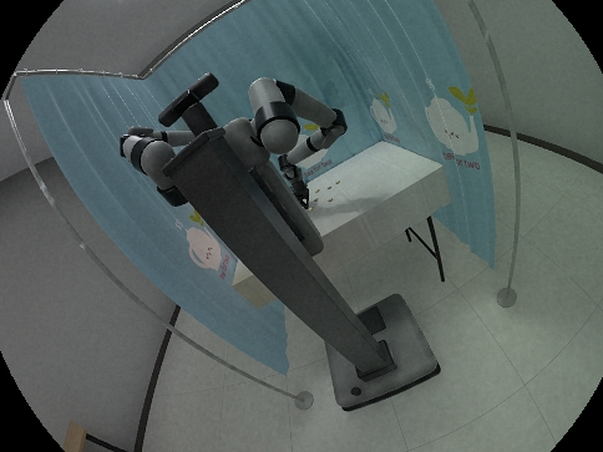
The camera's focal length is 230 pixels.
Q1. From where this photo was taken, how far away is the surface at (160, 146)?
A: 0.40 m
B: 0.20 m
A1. A

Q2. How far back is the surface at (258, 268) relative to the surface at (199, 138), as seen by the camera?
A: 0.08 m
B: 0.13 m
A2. B

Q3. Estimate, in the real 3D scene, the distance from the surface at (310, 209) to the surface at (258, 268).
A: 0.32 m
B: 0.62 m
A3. B

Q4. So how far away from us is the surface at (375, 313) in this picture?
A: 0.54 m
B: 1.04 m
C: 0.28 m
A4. B

